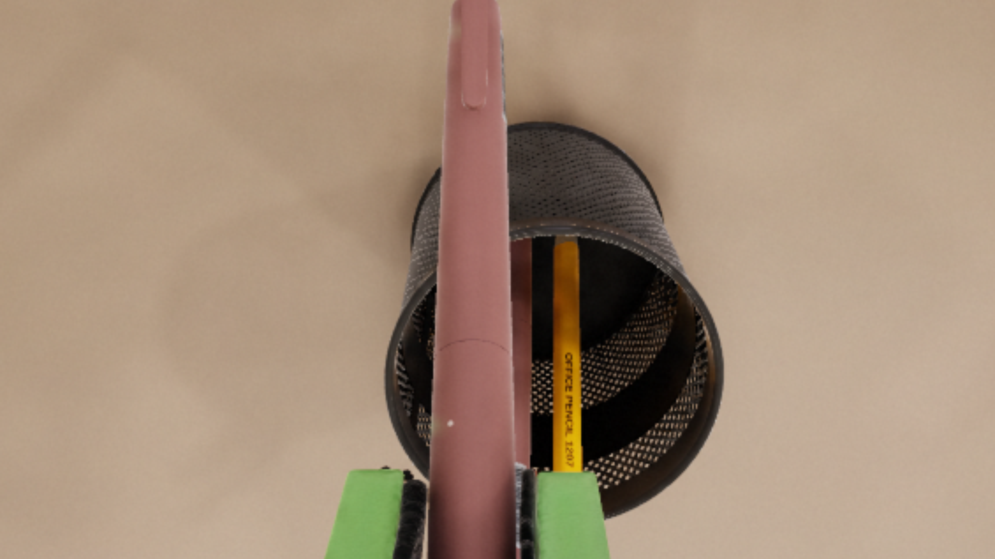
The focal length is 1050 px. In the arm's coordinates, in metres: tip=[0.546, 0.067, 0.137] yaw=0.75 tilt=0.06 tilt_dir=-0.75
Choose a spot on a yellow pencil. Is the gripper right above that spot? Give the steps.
Yellow pencil: pixel (567, 288)
Going straight down, the gripper lands at: (484, 116)
Offset right in the picture ≈ 0.023 m
Offset up in the picture ≈ -0.041 m
Picture right, in the arm's axes = (cos(yaw), sin(yaw)) = (cos(0.75), sin(0.75)) = (0.732, 0.682)
Picture up, in the arm's axes = (-sin(yaw), cos(yaw)) = (-0.682, 0.732)
Move = offset right × picture right + offset up × picture up = 0.023 × (0.732, 0.682) + (-0.041) × (-0.682, 0.732) = (0.045, -0.014) m
New position = tip + move = (0.546, 0.067) + (0.045, -0.014) = (0.591, 0.053) m
Distance to move = √(0.045² + (-0.014)²) = 0.047 m
Lined up (within 0.02 m)? 0.047 ≥ 0.02, so no
